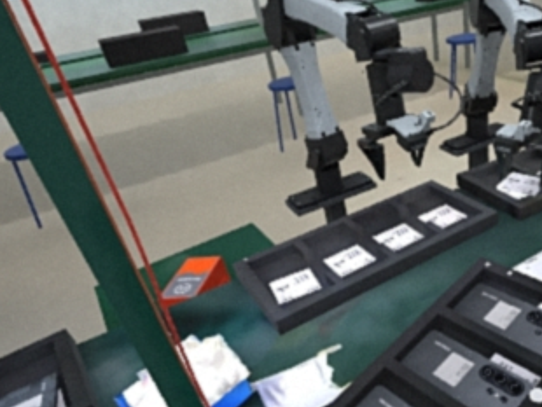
| depth of pixel (499, 140) | 78.2 centimetres |
| farther from camera (pixel (416, 130) vs the dark grey foam tray seen at (415, 206)) | The dark grey foam tray seen at (415, 206) |
| depth reading for pixel (486, 376) | 56.6 centimetres |
| front-most of pixel (224, 362), pixel (469, 365) | Pixel (469, 365) |
| range delta pixel (520, 217) minus pixel (425, 390) | 32.0 centimetres |
| est. distance the dark grey foam tray seen at (415, 206) to pixel (520, 217) | 23.1 centimetres |
